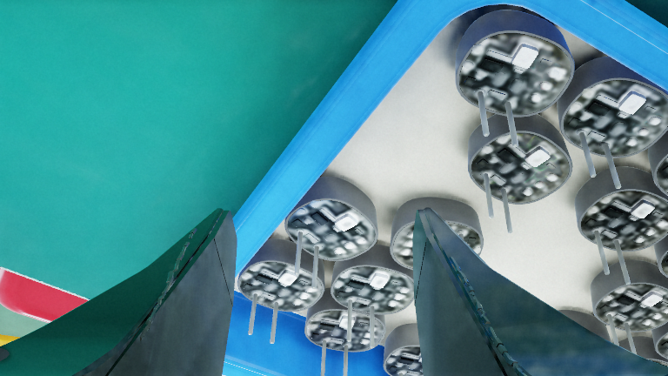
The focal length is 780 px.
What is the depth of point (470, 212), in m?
0.231
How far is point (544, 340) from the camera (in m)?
0.085
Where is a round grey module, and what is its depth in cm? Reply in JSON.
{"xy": [330, 236], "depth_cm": 23.1}
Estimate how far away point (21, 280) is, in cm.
66.2
